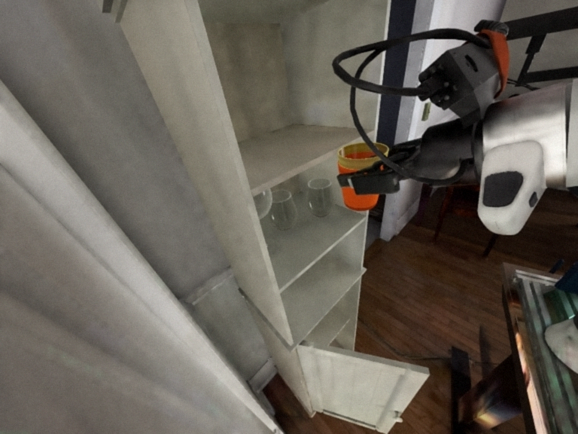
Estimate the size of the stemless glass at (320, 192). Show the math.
Actual size: about 12.2 cm
Opposite edges: (320, 177), (320, 217)
Apparent size = 217 - 177 = 40 px
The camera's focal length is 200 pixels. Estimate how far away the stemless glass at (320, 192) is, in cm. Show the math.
Depth = focal length * actual size / apparent size = 200 * 12.2 / 40 = 61.0 cm
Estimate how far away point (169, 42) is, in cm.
23.5
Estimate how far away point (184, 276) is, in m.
0.614
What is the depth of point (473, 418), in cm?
78.0
